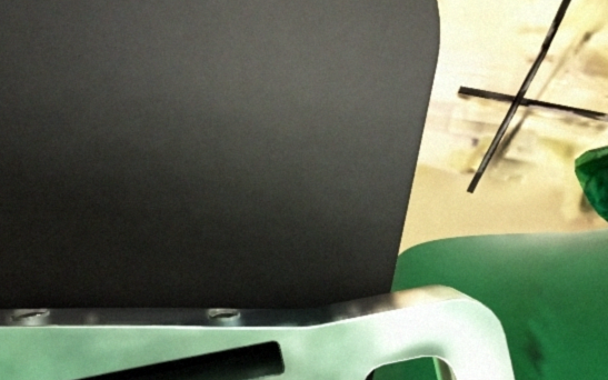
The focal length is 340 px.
> how far away is the surface at (532, 258) from the camera in this shot
Use millimetres. Number only.
568
> what's the gap in depth from the surface at (118, 319) to the surface at (255, 17)
Use millimetres. Number only.
23
> how far between the surface at (61, 250) and the surface at (255, 17)
Use millimetres. Number only.
112
> How far does the surface at (98, 289) lie from the point of view of this shot, in millimetres? Number only.
121
> At what distance from the camera does the surface at (40, 180) appear, in millimetres? Number only.
124
> What's the depth to the surface at (61, 250), in millimetres? Number only.
122
